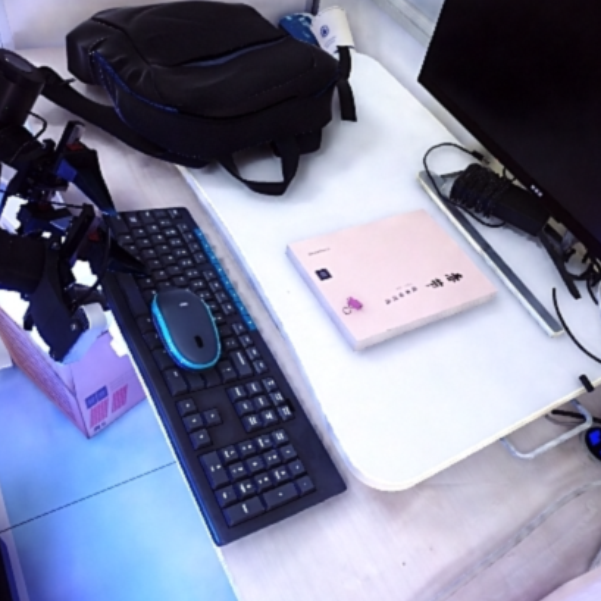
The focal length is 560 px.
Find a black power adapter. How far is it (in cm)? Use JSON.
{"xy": [488, 199], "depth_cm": 76.8}
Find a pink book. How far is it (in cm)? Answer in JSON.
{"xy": [423, 272], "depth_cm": 67.7}
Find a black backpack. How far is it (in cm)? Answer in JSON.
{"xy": [231, 102], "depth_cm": 75.2}
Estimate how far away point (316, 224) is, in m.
0.725
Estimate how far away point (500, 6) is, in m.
0.670
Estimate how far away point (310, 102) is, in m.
0.764
